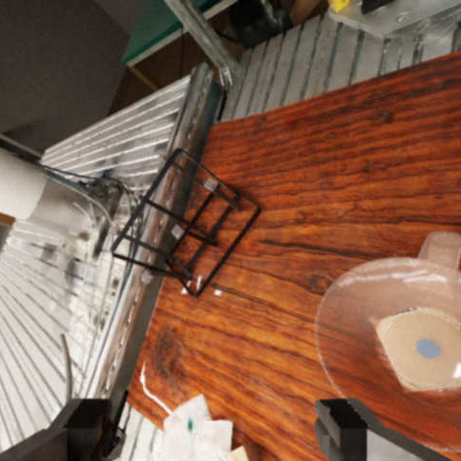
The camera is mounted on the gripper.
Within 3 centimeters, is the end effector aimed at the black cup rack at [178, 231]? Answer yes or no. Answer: No.
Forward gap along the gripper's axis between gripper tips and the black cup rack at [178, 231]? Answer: Roughly 26.1 centimeters.
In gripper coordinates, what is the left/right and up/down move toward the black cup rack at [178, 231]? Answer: Left 3.1 centimeters; up 6.4 centimeters.
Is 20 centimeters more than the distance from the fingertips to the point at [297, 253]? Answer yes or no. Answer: No.
